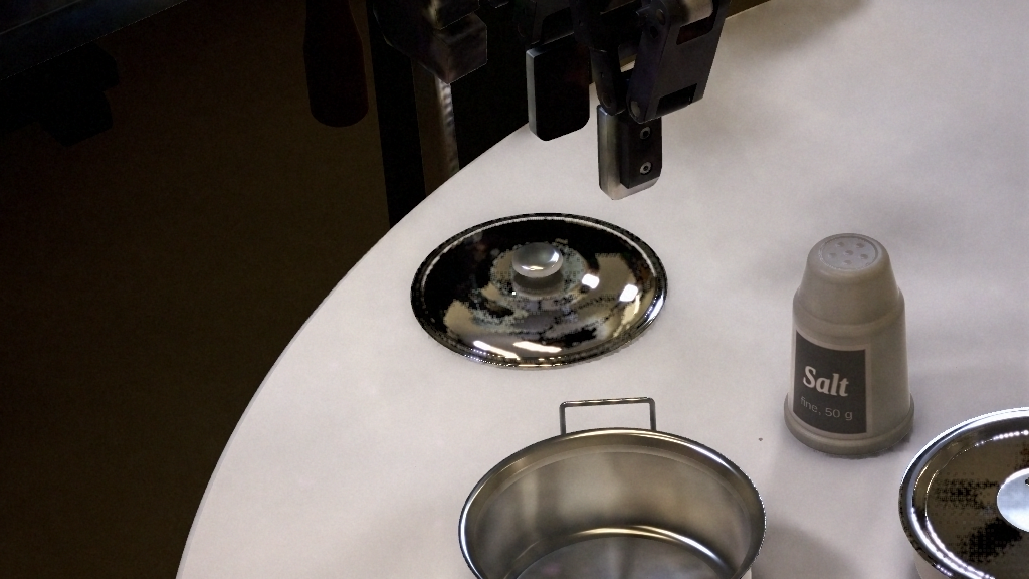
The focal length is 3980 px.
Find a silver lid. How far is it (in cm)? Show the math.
Position in the image: (526, 275)
Endpoints: (411, 290), (666, 290)
Size in the image = 666 - 411 = 255 px
Physical size ≈ 9.4 cm
Distance from the camera = focal length * physical size / size in the image = 3980 * 9.4 / 255 = 146.7 cm
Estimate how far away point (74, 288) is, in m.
2.73
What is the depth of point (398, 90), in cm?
168.4
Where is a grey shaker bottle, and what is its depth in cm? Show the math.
Position in the image: (842, 381)
Endpoints: (849, 233), (849, 456)
Size in the image = 456 - 233 = 223 px
Physical size ≈ 7.8 cm
Distance from the camera = focal length * physical size / size in the image = 3980 * 7.8 / 223 = 139.2 cm
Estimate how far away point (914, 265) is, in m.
1.47
